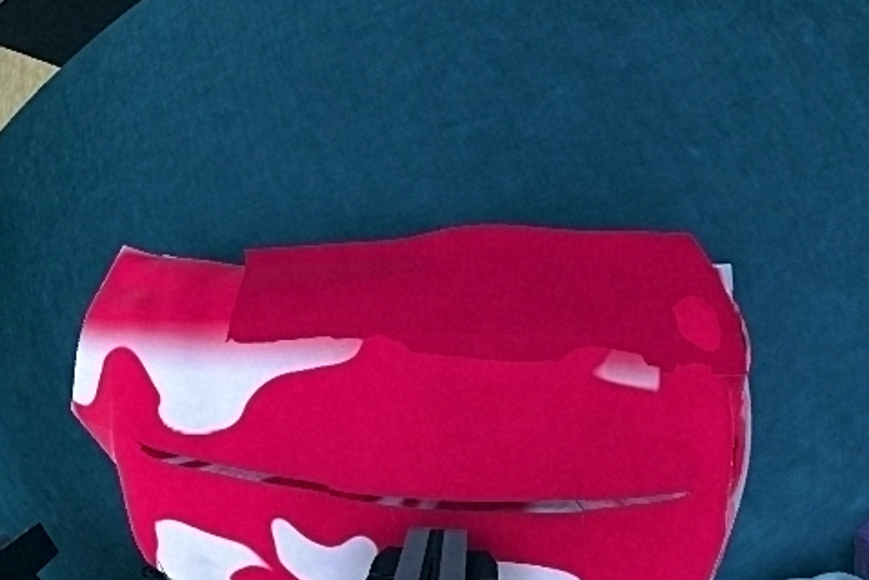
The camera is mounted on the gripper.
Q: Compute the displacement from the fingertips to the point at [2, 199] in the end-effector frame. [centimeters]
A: left: 35.5 cm; up: 10.8 cm; forward: 12.5 cm
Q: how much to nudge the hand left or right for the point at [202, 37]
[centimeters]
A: left: 14.8 cm
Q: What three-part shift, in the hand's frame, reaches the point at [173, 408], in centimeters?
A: left: 8.3 cm; up: 2.7 cm; forward: 2.3 cm
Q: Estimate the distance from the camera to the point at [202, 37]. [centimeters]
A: 20.5 cm
